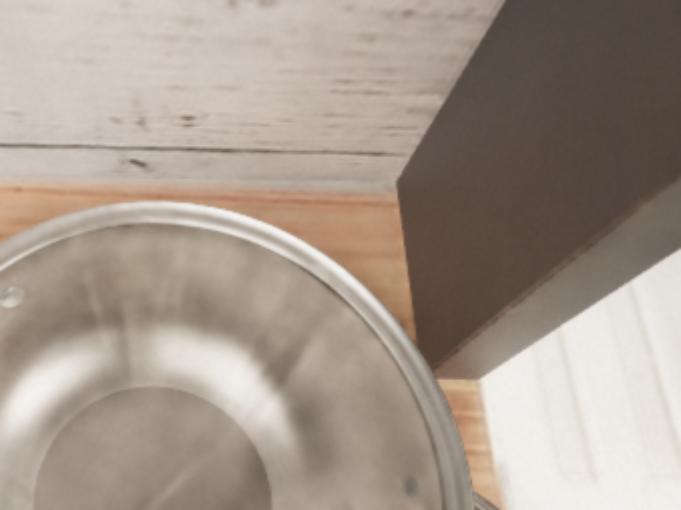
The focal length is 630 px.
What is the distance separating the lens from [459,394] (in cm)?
14.6

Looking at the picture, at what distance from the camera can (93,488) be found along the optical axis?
0.111m

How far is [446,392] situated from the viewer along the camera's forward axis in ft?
0.477

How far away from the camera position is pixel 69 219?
108 millimetres

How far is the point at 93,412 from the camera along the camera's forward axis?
4.66 inches

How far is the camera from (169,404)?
12.4 cm

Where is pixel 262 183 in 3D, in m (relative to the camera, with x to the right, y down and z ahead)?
(-0.022, -0.017, 0.160)

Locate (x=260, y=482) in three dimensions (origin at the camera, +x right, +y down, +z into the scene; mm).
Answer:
(-17, 46, 122)

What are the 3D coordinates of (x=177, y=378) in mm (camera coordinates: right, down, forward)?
(-35, 26, 127)

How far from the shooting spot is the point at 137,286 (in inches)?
4.80

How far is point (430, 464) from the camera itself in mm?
106

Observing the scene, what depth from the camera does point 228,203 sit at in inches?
6.08
